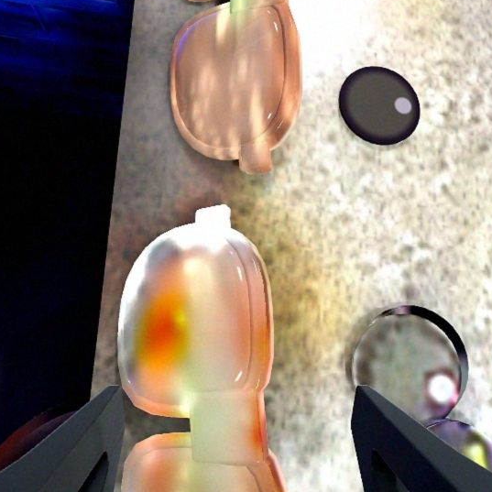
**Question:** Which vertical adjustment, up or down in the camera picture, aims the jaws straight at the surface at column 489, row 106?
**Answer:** Up

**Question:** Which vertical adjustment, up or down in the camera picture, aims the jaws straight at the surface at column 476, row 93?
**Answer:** Up

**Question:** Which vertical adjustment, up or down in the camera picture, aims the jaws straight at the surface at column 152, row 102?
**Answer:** Up

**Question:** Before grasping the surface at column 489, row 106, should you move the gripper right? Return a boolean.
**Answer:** True

